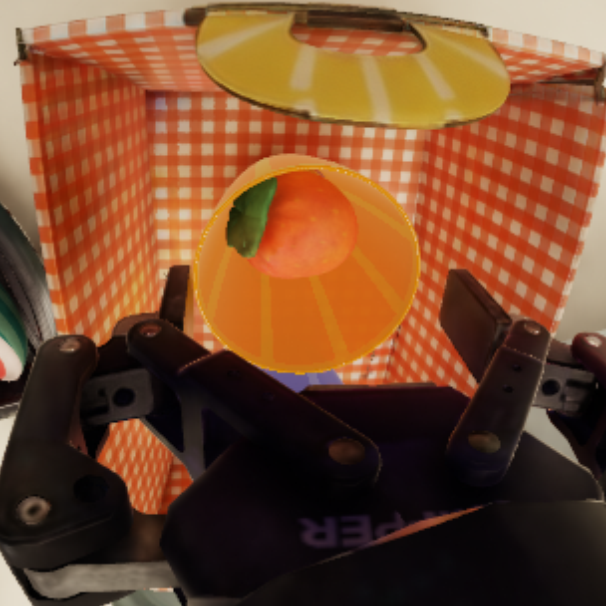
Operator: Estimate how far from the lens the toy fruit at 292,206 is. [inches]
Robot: 7.4
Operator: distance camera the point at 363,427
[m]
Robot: 0.094
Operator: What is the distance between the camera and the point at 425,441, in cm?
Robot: 9.1
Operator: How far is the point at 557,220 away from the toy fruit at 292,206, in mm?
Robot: 98
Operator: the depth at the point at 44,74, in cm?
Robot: 11.7
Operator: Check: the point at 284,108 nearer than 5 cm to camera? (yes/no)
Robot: no
